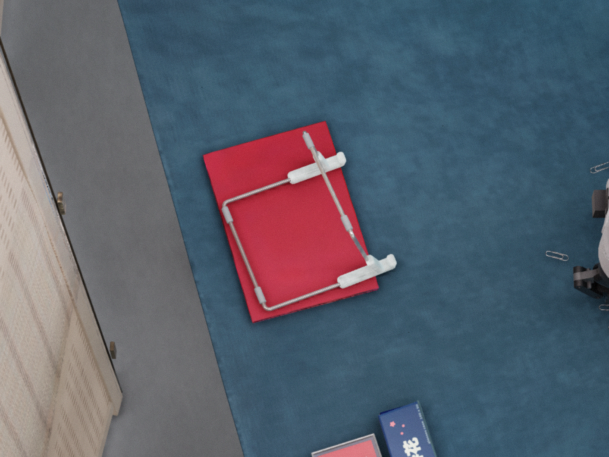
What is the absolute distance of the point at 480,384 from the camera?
9.343 feet

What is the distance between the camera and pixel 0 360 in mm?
2691

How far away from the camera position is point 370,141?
295.3 cm

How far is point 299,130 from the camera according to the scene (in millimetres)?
2946

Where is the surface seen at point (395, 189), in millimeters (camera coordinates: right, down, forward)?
(112, -48, 2931)

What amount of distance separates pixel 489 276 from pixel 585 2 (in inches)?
15.28

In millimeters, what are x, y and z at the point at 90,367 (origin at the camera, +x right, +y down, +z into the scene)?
(-295, 191, 3307)

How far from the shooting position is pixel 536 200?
2927 mm

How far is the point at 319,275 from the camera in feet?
9.459

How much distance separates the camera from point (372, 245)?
290.7 centimetres

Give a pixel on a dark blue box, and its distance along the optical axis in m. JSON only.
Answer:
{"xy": [402, 431], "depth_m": 2.790}

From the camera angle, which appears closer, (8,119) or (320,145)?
(8,119)

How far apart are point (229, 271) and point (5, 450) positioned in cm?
34.2

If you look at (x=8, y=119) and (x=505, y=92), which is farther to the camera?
(x=505, y=92)

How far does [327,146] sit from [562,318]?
35.5cm

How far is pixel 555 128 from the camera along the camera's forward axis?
2960 mm

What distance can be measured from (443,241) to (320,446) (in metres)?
0.296
